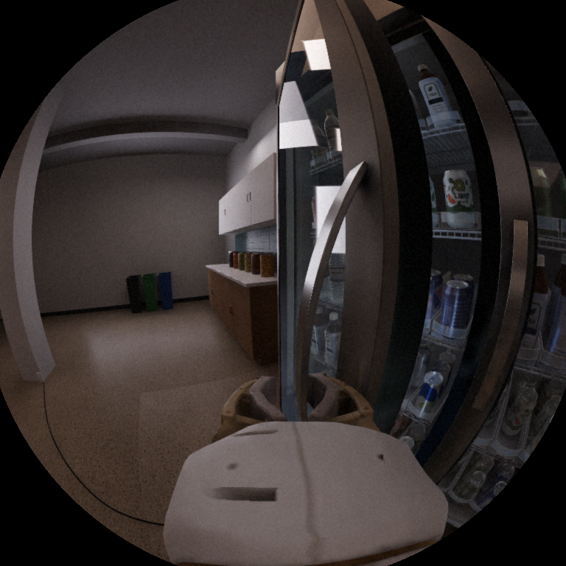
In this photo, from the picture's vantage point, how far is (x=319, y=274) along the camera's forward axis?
4.95 inches

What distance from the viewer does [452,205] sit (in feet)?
1.005

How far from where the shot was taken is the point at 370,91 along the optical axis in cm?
9.3

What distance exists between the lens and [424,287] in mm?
122

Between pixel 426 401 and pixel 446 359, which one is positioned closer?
pixel 426 401

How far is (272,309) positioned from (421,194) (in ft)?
6.456

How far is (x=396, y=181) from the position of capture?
0.349 ft

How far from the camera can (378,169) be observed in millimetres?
106

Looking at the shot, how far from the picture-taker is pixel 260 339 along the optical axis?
2.025 m

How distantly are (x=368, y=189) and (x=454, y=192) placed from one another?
35.4cm

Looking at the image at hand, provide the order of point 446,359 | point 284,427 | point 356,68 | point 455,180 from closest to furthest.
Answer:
point 284,427, point 356,68, point 455,180, point 446,359

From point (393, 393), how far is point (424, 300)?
0.262ft

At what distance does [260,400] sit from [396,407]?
123 mm

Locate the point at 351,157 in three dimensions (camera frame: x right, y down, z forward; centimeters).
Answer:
(5.5, -10.0, 13.8)

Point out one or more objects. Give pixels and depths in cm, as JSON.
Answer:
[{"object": "slim drink can", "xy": [432, 392], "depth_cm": 35.6}, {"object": "fridge door", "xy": [325, 118], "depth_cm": 19.0}, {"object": "tea bottle", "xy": [435, 105], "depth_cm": 25.5}, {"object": "blue drink container", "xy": [453, 310], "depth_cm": 32.6}, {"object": "white can", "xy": [455, 192], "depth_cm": 28.9}]

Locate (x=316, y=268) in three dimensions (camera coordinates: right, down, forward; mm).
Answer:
(21, -9, 129)

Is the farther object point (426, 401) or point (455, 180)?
point (426, 401)

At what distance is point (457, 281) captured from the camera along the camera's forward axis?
35.0 cm
